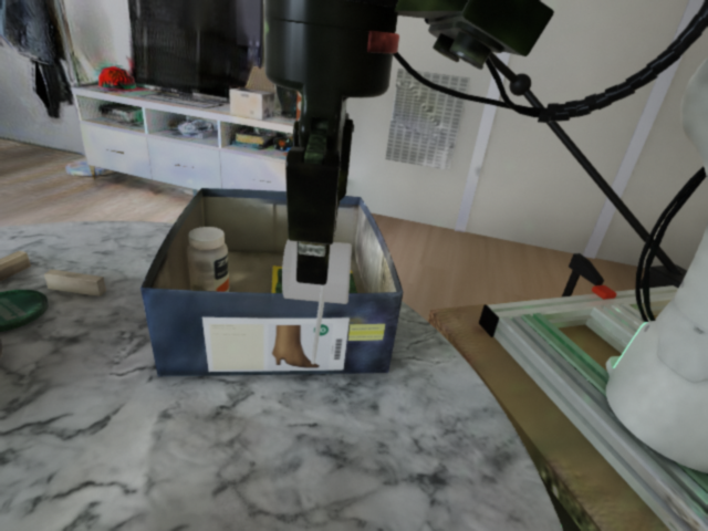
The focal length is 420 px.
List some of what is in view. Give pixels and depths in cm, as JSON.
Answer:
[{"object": "green round lid", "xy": [22, 308], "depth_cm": 53.7}, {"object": "wooden block", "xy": [92, 283], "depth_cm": 57.5}]

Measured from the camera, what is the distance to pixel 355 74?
219 mm

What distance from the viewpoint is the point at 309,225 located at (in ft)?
0.77

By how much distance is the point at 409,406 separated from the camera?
0.47m

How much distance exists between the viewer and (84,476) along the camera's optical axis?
14.23 inches

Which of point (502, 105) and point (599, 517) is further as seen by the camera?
point (599, 517)

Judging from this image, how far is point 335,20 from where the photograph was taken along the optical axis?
0.20 meters

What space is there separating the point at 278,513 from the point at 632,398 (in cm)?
39.0

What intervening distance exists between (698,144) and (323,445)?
1.492 ft

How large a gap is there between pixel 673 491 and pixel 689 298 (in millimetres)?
186

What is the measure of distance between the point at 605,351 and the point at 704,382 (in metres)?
0.25

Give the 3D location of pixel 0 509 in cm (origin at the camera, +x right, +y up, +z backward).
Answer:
(-28.1, -19.4, -33.1)

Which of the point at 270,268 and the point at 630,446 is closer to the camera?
the point at 630,446

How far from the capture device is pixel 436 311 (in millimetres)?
689

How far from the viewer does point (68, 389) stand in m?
0.44

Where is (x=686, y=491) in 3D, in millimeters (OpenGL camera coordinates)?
(325, -221, -408)

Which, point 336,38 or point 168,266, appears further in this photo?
point 168,266

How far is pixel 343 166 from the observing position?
0.832 ft
